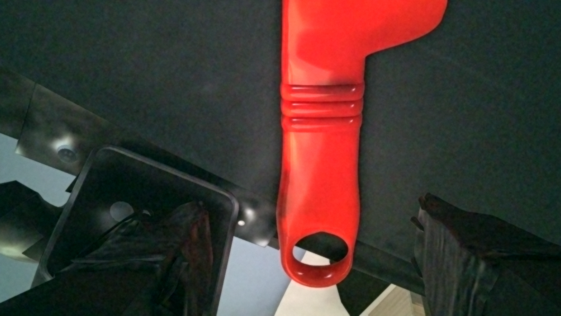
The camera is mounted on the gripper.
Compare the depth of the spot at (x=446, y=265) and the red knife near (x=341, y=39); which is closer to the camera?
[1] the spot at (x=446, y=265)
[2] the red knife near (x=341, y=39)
[1] the spot at (x=446, y=265)
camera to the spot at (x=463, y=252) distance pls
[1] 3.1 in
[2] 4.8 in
[1] 3.1 in
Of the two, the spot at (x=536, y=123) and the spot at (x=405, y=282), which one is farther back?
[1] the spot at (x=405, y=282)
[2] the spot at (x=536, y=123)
[1] the spot at (x=405, y=282)
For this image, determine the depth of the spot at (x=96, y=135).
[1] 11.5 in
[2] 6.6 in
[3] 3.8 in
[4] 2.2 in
[2] 6.6 in
